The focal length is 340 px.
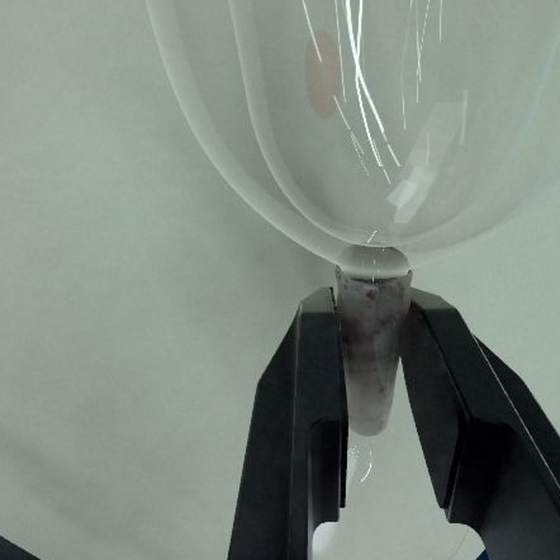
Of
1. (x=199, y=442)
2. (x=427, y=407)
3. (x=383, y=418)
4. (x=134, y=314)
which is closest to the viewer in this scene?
(x=427, y=407)

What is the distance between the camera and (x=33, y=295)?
13.2 cm

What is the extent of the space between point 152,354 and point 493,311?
20.9 cm

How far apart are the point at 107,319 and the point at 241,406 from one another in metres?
0.077

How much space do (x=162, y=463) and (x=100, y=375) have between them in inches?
2.18

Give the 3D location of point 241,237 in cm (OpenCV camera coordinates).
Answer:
(-1.7, -2.0, 14.9)

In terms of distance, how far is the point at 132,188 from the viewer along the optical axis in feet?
0.424

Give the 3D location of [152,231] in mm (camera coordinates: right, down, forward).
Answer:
(-50, -21, 137)

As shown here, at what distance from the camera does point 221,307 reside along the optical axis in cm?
15.7

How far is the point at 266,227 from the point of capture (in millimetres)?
151

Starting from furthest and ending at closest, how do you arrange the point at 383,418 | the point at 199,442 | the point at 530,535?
the point at 199,442 → the point at 383,418 → the point at 530,535

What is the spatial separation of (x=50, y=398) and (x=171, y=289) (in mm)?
62

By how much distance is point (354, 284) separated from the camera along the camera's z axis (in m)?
0.070

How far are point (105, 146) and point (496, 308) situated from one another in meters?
0.240

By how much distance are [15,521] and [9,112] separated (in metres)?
0.161

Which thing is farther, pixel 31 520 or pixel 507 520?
pixel 31 520

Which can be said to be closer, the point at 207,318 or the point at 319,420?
the point at 319,420

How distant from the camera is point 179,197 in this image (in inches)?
5.33

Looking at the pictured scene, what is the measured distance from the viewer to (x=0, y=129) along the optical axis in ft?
0.366

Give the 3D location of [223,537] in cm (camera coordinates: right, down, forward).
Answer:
(-2.9, 13.6, 20.2)

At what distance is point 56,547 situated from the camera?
0.558ft

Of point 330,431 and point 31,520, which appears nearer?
point 330,431

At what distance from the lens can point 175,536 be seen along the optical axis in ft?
0.626
